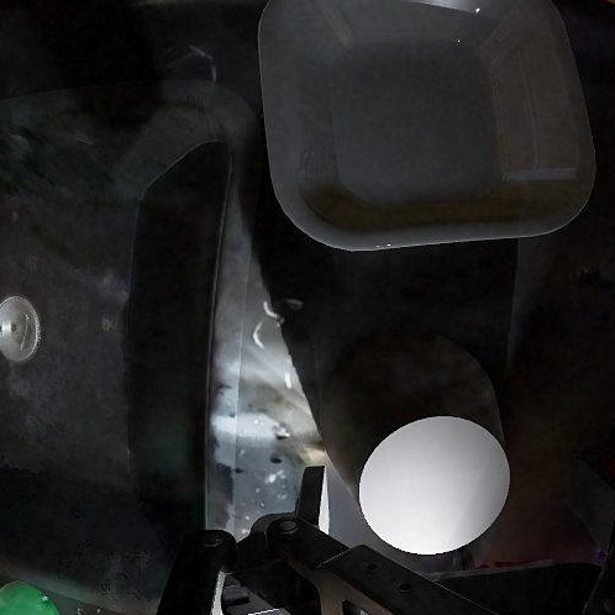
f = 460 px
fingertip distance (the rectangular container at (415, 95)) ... 17 cm
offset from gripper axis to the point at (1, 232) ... 34 cm left; 12 cm up
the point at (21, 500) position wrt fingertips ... 32 cm left; 10 cm down; 12 cm forward
